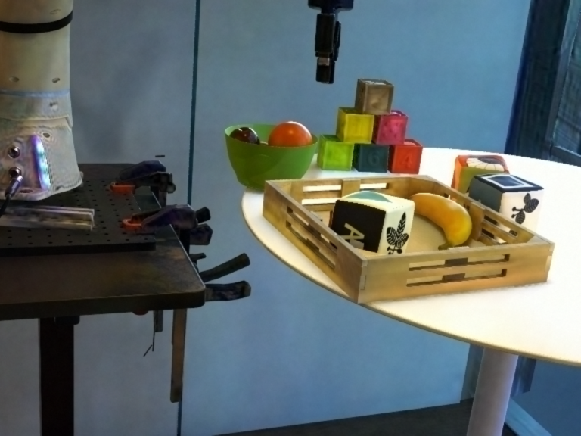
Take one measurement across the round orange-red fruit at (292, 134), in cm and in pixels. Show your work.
True size ≈ 6.4 cm
Edges: (270, 134), (310, 134)
Size in pixels = 310 - 270 = 40 px
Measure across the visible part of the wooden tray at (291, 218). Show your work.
True size ≈ 32.2 cm
Edges: (291, 242), (536, 233)
Size in pixels = √((536 - 291)² + (242 - 233)²) = 245 px
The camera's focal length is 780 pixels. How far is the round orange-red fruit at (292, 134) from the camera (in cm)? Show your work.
Depth = focal length · true size / size in pixels = 780 · 6.4 / 40 = 124.8 cm
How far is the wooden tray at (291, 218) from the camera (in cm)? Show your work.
Depth = focal length · true size / size in pixels = 780 · 32.2 / 245 = 102.5 cm
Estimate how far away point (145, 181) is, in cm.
129.2
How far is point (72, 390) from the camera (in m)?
1.24
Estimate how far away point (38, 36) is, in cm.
104.4
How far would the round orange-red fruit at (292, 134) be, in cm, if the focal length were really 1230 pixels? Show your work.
Depth = focal length · true size / size in pixels = 1230 · 6.4 / 40 = 196.8 cm
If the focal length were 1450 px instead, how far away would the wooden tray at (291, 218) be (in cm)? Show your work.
Depth = focal length · true size / size in pixels = 1450 · 32.2 / 245 = 190.6 cm
